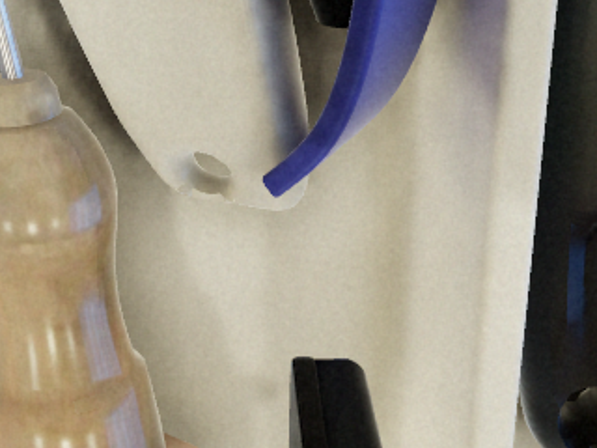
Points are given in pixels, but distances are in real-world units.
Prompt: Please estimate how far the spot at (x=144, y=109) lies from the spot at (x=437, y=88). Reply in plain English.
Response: distance from the spot at (x=144, y=109) to the spot at (x=437, y=88) is roughly 4.2 cm

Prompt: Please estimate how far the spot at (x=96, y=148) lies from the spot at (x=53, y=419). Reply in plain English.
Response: distance from the spot at (x=96, y=148) to the spot at (x=53, y=419) is roughly 4.1 cm

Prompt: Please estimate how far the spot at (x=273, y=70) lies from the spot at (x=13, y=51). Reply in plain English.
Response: distance from the spot at (x=273, y=70) to the spot at (x=13, y=51) is roughly 3.8 cm

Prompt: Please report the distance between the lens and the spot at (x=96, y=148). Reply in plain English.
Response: The distance from the camera to the spot at (x=96, y=148) comes out to 18.8 cm.

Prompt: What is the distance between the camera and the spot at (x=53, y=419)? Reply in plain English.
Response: The depth of the spot at (x=53, y=419) is 18.9 cm.

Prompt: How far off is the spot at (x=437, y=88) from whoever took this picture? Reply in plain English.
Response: The spot at (x=437, y=88) sits 18.5 cm from the camera.

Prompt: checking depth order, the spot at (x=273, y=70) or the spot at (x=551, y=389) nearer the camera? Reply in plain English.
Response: Weighing the spot at (x=273, y=70) against the spot at (x=551, y=389) for camera distance, the nearer is the spot at (x=273, y=70).

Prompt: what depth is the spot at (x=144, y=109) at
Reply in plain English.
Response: The z-distance from the camera to the spot at (x=144, y=109) is 18.3 cm.

